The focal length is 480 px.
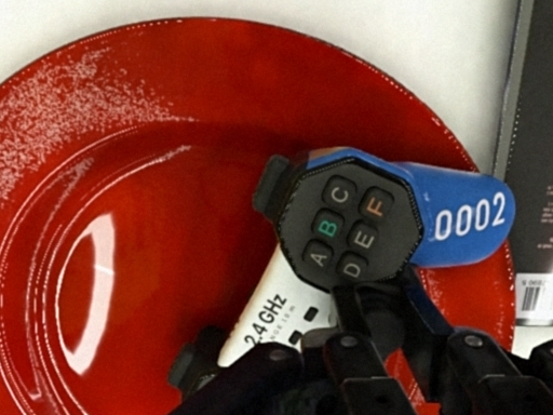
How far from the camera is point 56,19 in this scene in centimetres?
19.7

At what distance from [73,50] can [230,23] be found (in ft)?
0.18

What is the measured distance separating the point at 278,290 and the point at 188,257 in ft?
0.19

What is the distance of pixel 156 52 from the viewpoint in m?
0.18

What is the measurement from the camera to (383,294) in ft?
0.53

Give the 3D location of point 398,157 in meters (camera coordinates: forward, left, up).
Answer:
(0.191, -0.047, 0.019)

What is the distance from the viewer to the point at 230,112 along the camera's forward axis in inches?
7.48

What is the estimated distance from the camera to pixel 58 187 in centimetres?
19.8

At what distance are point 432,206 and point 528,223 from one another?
68mm

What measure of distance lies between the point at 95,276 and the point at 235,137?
0.09 meters

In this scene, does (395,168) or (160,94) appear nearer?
(395,168)

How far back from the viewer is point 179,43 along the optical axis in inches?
6.97

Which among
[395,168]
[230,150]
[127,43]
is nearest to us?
[395,168]

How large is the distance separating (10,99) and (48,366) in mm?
123

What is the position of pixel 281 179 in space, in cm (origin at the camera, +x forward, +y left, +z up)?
(16.4, -0.2, 0.8)

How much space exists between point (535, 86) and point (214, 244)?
14.1 cm

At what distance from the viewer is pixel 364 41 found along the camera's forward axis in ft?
0.66

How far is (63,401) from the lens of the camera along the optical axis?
225mm

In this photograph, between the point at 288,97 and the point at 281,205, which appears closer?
the point at 281,205

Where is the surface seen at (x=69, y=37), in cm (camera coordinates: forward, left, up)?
(19.8, 8.2, 6.6)

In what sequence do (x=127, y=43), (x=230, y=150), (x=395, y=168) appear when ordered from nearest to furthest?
(x=395, y=168)
(x=127, y=43)
(x=230, y=150)

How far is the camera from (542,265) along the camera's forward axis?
0.20m
